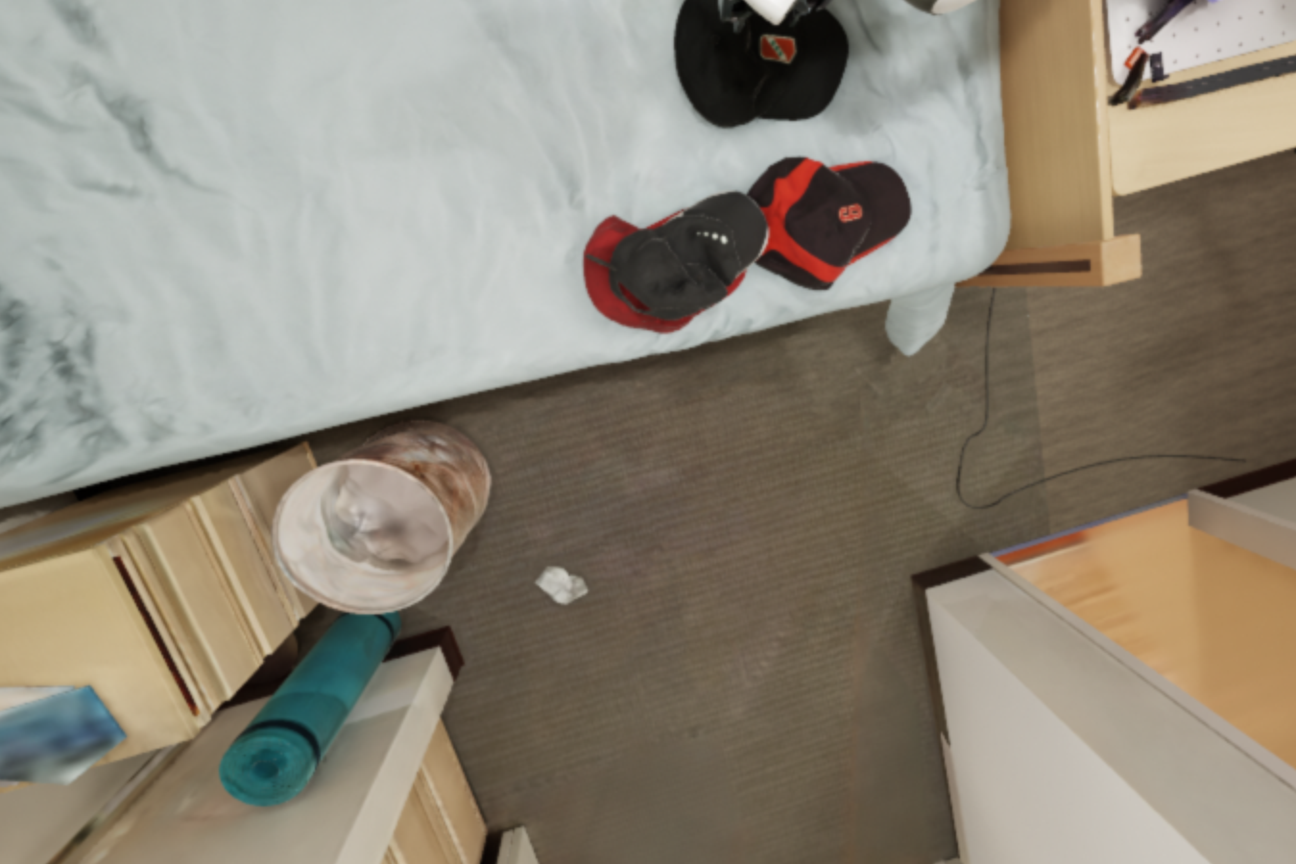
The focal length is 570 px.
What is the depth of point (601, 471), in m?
1.804
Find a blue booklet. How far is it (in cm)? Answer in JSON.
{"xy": [54, 730], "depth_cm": 101.8}
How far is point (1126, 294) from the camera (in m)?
1.937
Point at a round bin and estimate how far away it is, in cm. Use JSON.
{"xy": [371, 500], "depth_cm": 152.4}
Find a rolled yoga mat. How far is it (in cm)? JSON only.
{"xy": [283, 738], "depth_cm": 124.2}
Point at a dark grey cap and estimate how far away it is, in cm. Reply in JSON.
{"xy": [657, 273], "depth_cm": 82.3}
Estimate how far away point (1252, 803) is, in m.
1.104
